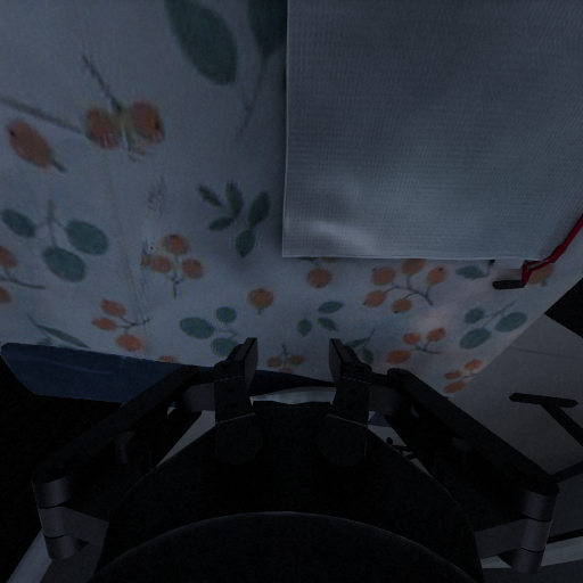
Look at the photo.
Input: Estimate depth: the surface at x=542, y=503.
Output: ~5.1 cm.
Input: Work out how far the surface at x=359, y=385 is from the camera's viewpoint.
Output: ~8.5 cm.
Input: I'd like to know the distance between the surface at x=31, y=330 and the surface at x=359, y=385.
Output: ~33.8 cm.
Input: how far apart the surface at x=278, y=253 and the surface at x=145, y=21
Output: ~14.9 cm.
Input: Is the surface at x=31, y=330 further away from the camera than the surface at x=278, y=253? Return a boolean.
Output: True
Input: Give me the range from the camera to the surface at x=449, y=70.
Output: ~12.3 cm.
